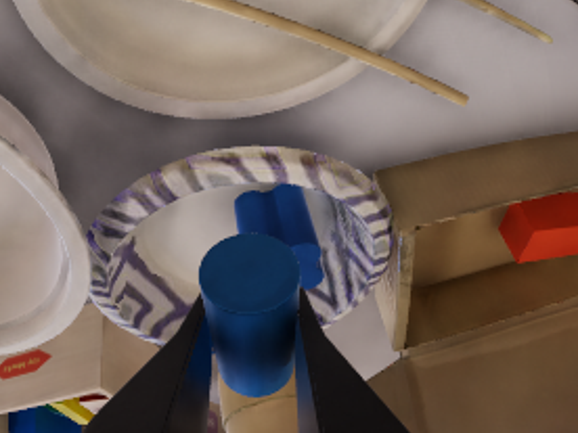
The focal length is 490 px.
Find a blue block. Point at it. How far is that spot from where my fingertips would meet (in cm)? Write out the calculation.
Where the fingertips would meet: pixel (257, 301), depth ≈ 16.7 cm
Blue block: pixel (243, 289), depth ≈ 13.4 cm
Ahead = object depth - fingertip depth = 13.4 - 16.7 = -3.3 cm
Right of the fingertips ≈ -0.2 cm
Down from the fingertips ≈ -0.7 cm
Total distance = √(ahead² + right² + down²) = √((-3.3)² + (-0.2)² + (-0.7)²) = 3.4 cm
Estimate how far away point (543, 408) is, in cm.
28.8
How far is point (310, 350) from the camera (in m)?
0.132
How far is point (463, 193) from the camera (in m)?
0.218
